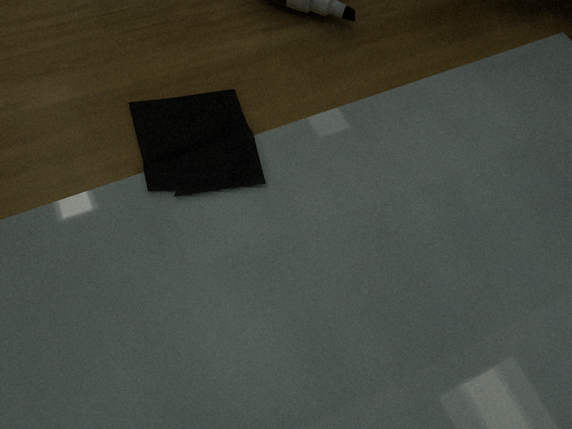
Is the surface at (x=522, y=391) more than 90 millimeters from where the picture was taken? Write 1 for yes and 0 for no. 1
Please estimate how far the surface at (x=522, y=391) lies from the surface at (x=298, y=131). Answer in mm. As the crow flies, the surface at (x=522, y=391) to the surface at (x=298, y=131) is 140 millimeters.
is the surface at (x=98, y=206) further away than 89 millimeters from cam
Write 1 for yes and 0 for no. 1
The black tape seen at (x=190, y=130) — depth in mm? The camera is separated from the black tape seen at (x=190, y=130) by 248 millimeters.
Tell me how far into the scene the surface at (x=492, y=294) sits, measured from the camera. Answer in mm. Looking through the camera, the surface at (x=492, y=294) is about 232 millimeters away.
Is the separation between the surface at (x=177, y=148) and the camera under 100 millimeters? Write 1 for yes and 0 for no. 0
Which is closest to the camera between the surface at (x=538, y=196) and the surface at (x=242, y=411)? Of the surface at (x=538, y=196) and the surface at (x=242, y=411), the lower depth value goes to the surface at (x=242, y=411).
